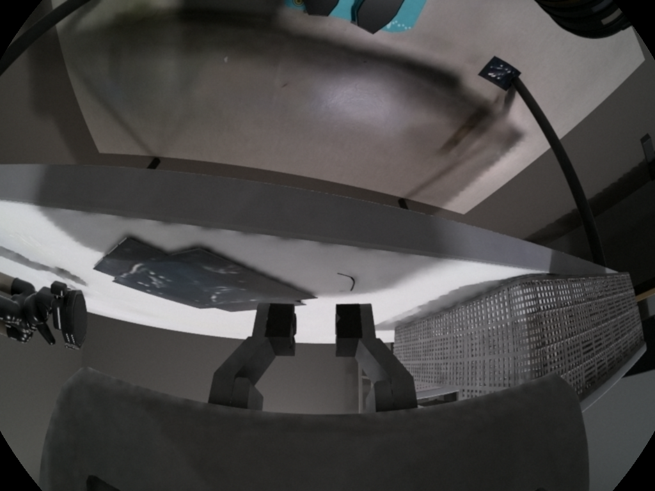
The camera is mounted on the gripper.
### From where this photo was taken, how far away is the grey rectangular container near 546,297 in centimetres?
15.4 centimeters

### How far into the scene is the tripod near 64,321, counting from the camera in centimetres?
14.8 centimeters

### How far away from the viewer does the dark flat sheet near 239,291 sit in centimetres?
17.9 centimeters

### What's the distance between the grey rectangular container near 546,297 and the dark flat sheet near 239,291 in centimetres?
24.2 centimeters

